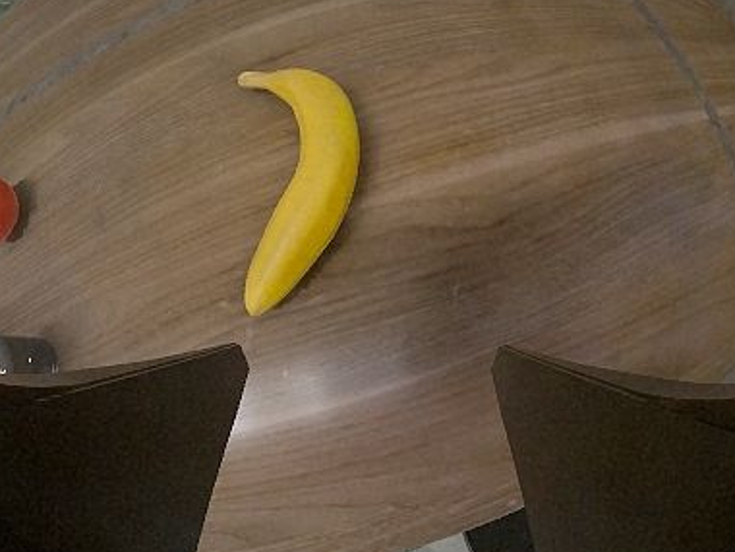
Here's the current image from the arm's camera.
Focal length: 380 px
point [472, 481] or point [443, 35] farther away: point [443, 35]
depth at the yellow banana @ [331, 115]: 20.4 centimetres
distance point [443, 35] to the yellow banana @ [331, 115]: 12.9 centimetres
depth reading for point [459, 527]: 20.1 centimetres
